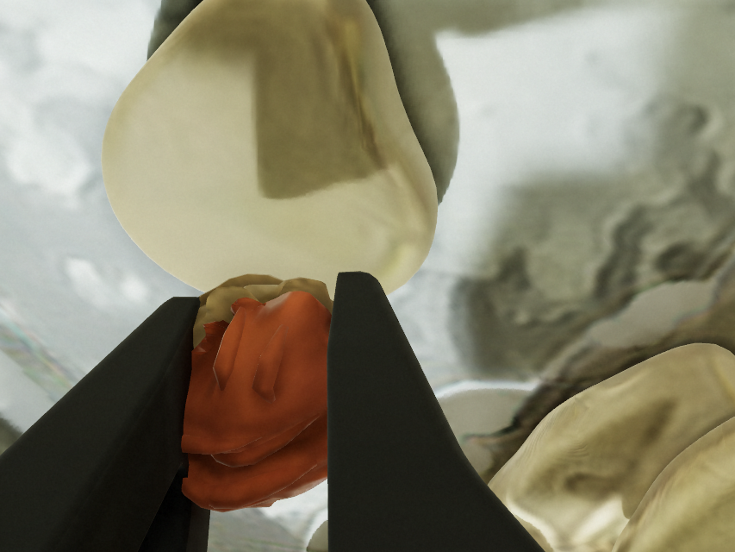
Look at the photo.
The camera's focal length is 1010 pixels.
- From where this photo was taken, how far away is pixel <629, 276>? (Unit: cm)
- About 13.1 centimetres.
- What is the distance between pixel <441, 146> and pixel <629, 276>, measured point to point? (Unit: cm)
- About 3.2 centimetres.
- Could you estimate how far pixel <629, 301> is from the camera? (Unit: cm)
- About 13.4 centimetres.
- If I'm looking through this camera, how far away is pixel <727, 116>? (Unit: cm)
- About 11.6 centimetres.
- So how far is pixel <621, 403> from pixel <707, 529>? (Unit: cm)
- About 2.0 centimetres.
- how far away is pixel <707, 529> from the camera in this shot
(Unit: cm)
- About 11.5 centimetres.
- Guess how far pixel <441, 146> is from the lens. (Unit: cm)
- About 11.9 centimetres.
